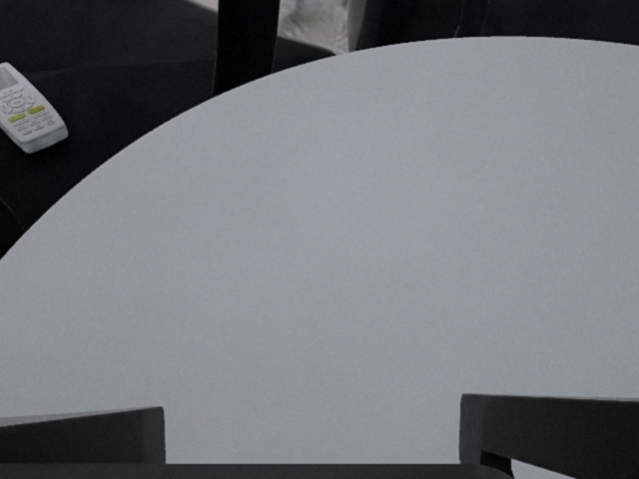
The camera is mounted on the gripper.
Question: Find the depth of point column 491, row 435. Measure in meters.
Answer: approx. 0.104 meters

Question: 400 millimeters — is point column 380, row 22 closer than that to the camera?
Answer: nope

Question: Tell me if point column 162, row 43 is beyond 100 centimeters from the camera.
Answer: nope

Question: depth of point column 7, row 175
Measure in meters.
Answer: approx. 0.560 meters

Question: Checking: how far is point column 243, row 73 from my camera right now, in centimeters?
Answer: approx. 48.7 centimeters

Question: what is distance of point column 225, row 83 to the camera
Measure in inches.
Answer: approx. 19.4 inches

